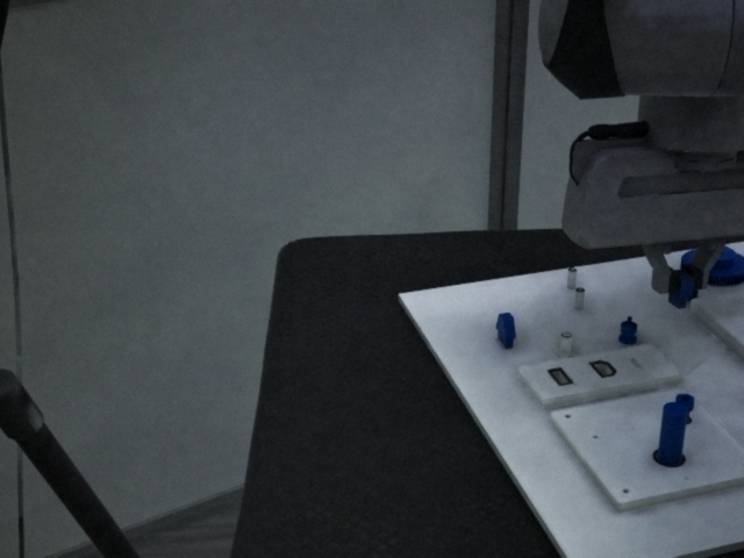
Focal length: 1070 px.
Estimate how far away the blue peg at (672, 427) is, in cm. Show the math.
Actual size ≈ 4.4 cm
Edges: (668, 464), (676, 402)
Size in the image = √((676 − 668)² + (464 − 402)²) = 63 px
Distance = focal length × actual size ÷ size in the image = 1070 × 4.4 ÷ 63 = 74.7 cm
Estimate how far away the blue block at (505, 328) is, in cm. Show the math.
Actual size ≈ 2.9 cm
Edges: (504, 312), (508, 348)
Size in the image = √((508 − 504)² + (348 − 312)²) = 36 px
Distance = focal length × actual size ÷ size in the image = 1070 × 2.9 ÷ 36 = 86.2 cm
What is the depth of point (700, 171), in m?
0.809
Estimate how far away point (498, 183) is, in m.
1.842
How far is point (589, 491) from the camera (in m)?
0.715
